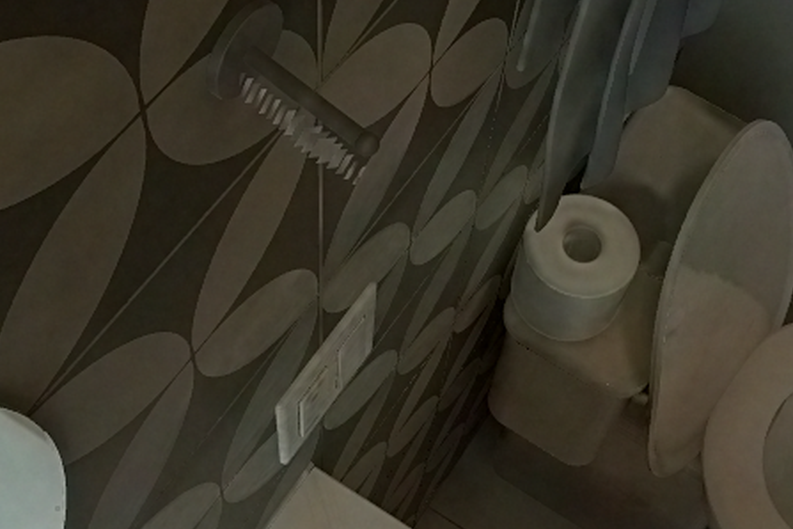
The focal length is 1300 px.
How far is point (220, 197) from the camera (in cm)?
59.0
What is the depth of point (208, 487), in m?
0.820
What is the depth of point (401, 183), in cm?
85.7
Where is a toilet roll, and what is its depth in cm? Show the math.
Position in the image: (589, 256)
Edges: (550, 338), (597, 198)
Size in pixels = √((597 - 550)² + (338 - 198)²) = 148 px
Actual size ≈ 15.4 cm
Distance = focal length · actual size / size in pixels = 1300 · 15.4 / 148 = 135.3 cm
